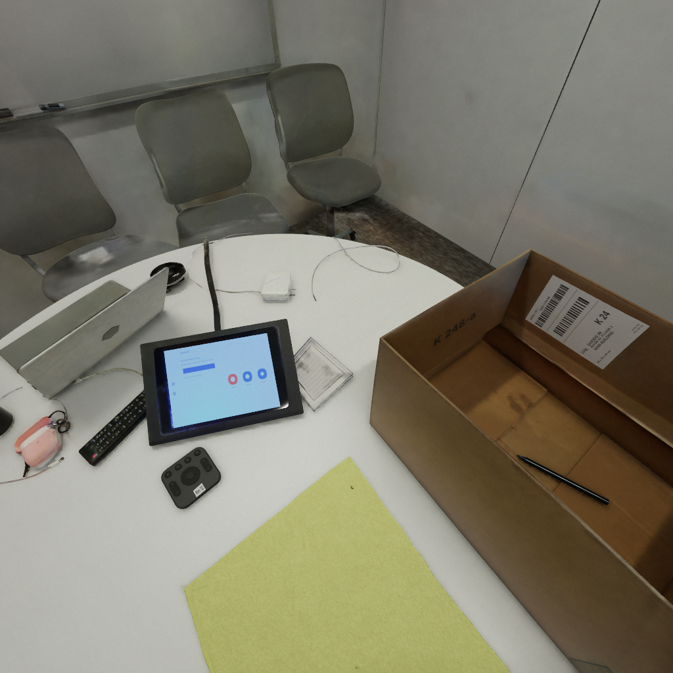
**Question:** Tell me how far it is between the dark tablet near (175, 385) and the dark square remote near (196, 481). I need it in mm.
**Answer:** 187

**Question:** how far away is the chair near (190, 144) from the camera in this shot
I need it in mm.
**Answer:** 1473

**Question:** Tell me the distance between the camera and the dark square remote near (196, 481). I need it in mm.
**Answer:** 571

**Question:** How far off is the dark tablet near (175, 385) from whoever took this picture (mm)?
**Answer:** 636

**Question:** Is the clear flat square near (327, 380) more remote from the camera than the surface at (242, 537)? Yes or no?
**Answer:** yes

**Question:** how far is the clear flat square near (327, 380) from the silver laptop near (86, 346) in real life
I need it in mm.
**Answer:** 487

